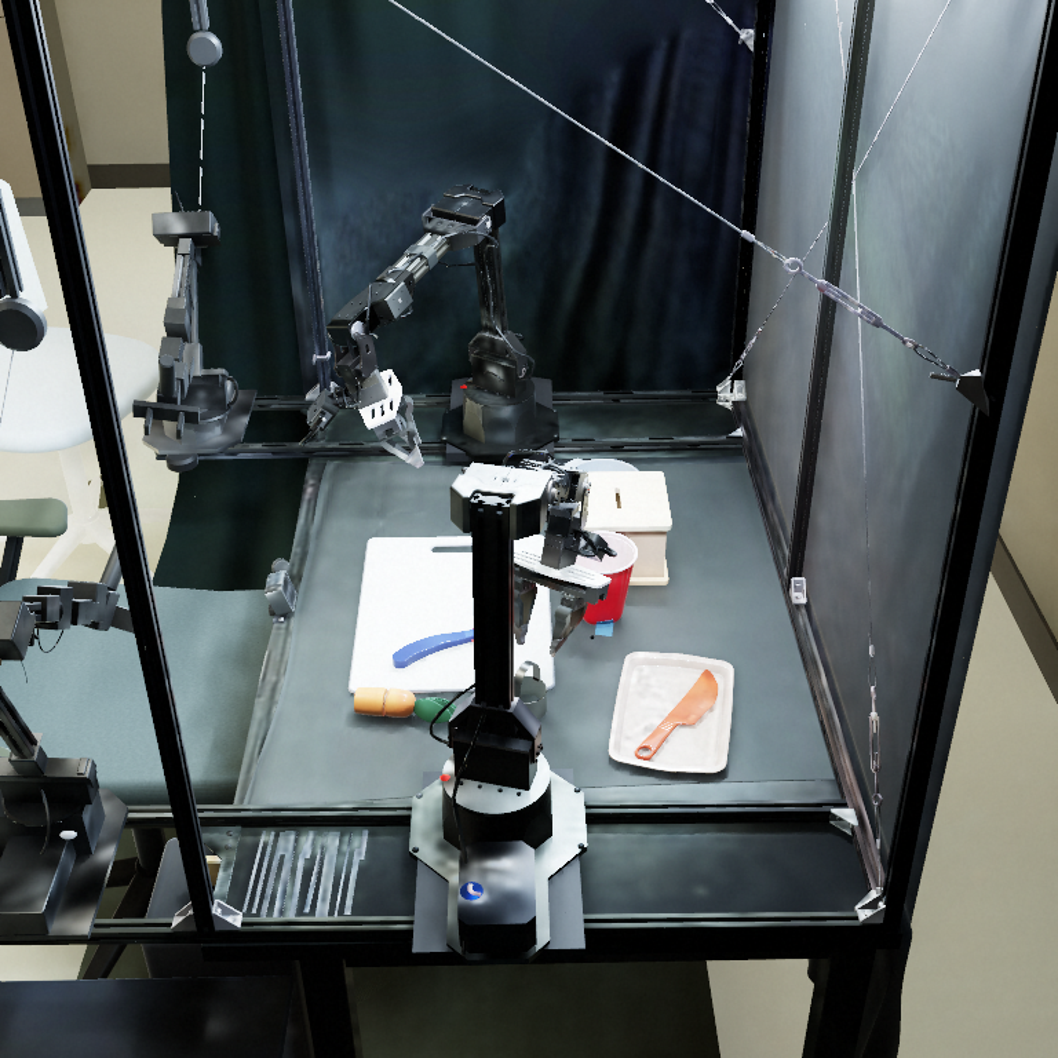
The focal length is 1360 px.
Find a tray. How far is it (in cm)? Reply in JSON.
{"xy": [649, 689], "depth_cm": 182.9}
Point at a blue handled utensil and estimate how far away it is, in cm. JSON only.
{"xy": [413, 650], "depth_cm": 187.1}
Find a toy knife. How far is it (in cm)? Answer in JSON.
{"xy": [682, 711], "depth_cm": 178.4}
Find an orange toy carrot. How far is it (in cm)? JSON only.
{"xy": [396, 704], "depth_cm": 176.8}
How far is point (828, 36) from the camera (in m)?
1.765
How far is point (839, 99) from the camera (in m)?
1.711
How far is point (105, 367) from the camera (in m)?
1.112
